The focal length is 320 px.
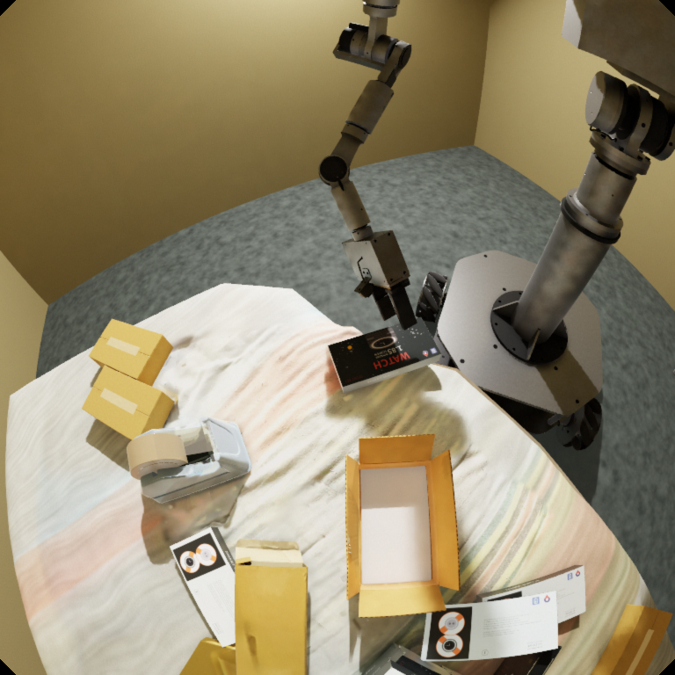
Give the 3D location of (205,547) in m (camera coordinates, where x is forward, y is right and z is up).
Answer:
(0.421, -0.219, -0.346)

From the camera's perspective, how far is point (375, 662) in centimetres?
31.7

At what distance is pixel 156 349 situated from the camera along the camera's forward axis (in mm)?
627

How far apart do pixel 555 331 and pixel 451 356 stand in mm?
333

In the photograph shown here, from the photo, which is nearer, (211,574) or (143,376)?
(211,574)

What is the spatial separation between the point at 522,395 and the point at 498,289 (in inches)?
13.58

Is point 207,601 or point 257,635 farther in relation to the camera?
point 207,601

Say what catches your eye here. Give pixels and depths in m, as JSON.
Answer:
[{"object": "brown cardboard box", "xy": [123, 393], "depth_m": 0.562}, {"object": "black smartwatch box", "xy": [402, 351], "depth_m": 0.602}, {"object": "watch box", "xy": [527, 627], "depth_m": 0.260}]

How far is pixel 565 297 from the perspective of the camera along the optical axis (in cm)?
59.5

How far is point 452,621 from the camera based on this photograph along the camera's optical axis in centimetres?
31.7

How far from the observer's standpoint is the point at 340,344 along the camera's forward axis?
62.0 cm

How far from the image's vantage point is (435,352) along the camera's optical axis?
59.4cm

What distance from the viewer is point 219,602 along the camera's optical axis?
1.204 ft

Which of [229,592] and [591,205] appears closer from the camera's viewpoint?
[229,592]

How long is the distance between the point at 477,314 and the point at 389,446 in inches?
21.46

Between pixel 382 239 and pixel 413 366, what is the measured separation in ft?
0.805

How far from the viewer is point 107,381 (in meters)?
0.581

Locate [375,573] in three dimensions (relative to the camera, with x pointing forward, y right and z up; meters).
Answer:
(0.397, 0.058, -0.361)
